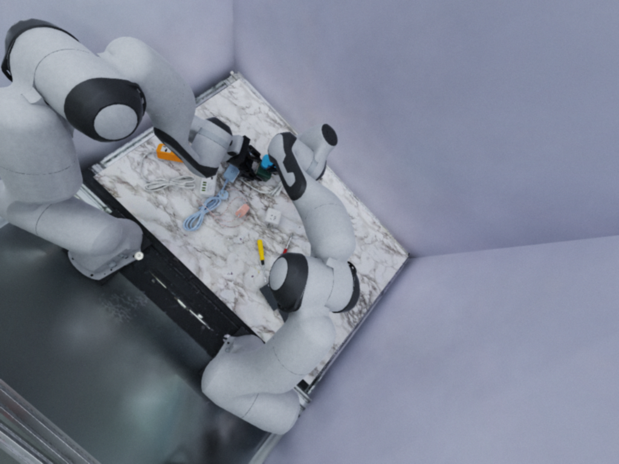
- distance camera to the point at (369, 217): 120.2cm.
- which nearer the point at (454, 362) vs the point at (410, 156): The point at (454, 362).
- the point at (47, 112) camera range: 41.0cm.
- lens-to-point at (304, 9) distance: 73.6cm.
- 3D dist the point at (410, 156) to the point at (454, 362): 60.0cm.
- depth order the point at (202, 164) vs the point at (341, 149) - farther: The point at (341, 149).
